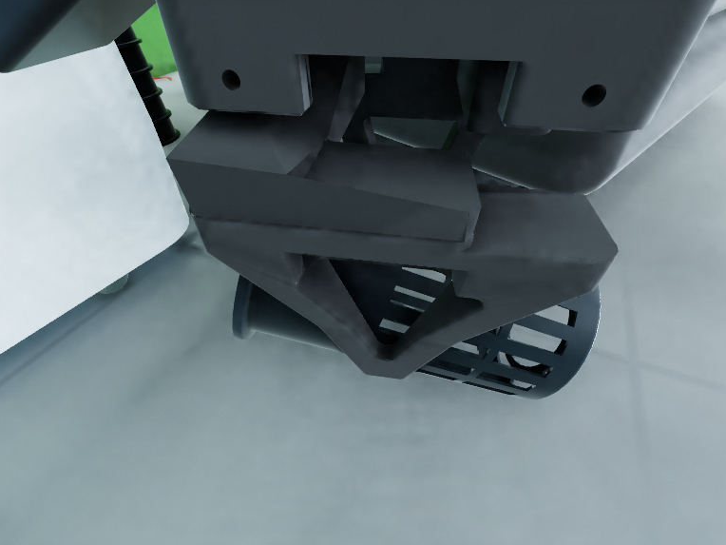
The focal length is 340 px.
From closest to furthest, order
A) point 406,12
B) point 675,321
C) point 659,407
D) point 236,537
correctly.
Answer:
point 406,12, point 236,537, point 659,407, point 675,321

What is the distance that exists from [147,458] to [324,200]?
0.169 metres

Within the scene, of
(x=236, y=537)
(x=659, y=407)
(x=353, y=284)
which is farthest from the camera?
(x=659, y=407)

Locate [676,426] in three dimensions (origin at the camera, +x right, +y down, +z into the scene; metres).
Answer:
(0.139, 0.068, 0.153)

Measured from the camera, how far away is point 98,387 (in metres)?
0.183

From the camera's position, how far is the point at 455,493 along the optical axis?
13.9 centimetres

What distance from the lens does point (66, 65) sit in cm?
15.2

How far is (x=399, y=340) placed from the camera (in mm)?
103

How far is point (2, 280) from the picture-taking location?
16.0 cm

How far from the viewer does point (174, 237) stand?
23.1 cm

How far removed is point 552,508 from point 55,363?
259 mm

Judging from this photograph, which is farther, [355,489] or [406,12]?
[355,489]

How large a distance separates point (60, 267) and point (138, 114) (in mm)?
92

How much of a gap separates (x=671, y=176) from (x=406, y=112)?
325 millimetres

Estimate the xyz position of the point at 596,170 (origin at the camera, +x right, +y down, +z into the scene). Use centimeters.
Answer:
(12.3, -5.4, 18.1)

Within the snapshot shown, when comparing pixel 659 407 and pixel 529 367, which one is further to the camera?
pixel 659 407

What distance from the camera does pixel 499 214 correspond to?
57mm

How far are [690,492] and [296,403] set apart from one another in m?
0.166

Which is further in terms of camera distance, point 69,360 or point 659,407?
point 69,360

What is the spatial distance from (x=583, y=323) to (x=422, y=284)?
55 mm

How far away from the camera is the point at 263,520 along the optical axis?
135 millimetres

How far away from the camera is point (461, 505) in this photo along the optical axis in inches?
5.33

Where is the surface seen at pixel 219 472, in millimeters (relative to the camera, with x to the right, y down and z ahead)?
(-62, 86, 149)
